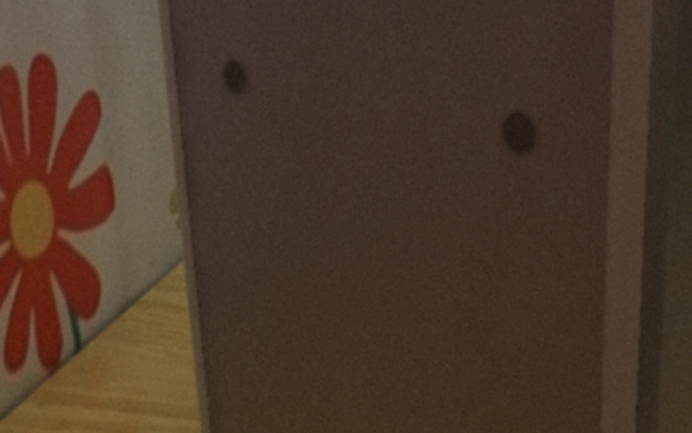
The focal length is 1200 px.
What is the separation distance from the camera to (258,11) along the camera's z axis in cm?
37.1

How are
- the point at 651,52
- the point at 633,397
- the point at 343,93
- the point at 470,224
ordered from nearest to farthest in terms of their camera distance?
the point at 651,52 → the point at 633,397 → the point at 470,224 → the point at 343,93

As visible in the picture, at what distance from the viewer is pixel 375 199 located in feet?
1.167

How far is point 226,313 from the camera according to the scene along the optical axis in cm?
42.6

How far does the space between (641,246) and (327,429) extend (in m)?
0.149

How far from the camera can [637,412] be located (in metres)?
0.309

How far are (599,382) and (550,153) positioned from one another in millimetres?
63

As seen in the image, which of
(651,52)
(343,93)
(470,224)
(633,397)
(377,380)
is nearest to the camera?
(651,52)

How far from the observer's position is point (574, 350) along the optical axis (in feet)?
1.038

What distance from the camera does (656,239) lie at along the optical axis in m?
0.294

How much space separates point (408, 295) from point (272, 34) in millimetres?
90

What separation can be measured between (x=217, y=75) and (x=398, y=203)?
83 mm

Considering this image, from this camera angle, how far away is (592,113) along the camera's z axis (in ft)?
0.959

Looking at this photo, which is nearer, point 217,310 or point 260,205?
point 260,205

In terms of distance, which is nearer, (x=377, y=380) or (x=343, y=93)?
(x=343, y=93)

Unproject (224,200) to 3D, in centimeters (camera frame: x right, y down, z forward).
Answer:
(-4.1, -0.5, 40.9)

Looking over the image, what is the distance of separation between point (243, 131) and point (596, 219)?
136 mm

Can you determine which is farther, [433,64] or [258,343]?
[258,343]

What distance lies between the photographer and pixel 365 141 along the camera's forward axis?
35.2 cm

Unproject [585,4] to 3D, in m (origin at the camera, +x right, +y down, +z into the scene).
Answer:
(0.057, -0.051, 0.285)

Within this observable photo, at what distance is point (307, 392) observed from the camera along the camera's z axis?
40.5 cm

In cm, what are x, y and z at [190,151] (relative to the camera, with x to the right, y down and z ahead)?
(-5.3, -2.2, 41.5)

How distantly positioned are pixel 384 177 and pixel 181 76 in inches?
3.72
